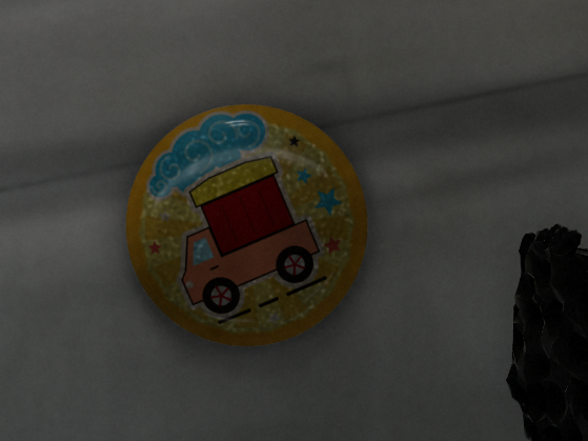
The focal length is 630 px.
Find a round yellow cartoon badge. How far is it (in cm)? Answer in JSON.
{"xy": [204, 201], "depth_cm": 10.8}
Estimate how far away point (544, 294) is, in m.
0.069
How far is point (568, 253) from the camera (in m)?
0.066
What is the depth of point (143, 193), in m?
0.110
